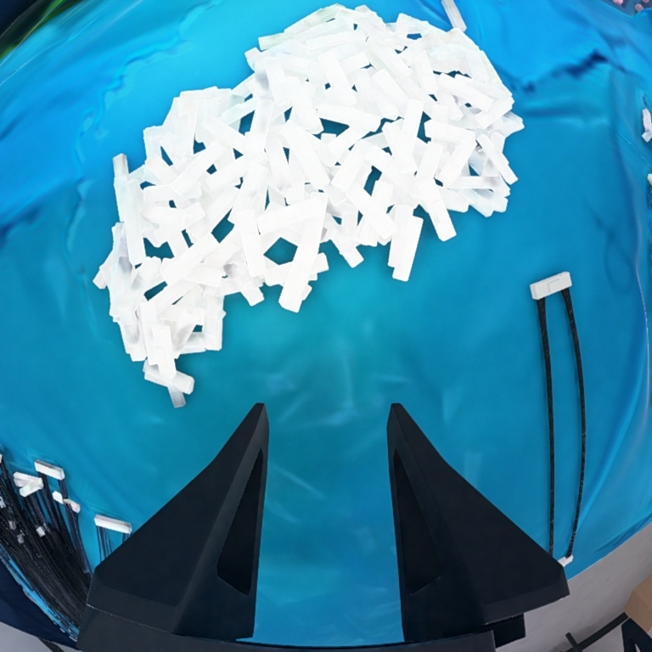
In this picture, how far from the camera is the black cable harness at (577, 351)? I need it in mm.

About 173 millimeters from the camera.

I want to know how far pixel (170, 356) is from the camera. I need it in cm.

Estimated at 14.8 centimeters.

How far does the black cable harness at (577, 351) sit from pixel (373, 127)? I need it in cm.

My estimate is 17.9 centimeters.

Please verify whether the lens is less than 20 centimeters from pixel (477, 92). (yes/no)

yes

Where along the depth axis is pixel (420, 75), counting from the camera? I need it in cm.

Roughly 13.2 centimeters.

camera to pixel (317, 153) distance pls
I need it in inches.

It's about 5.5 inches away.

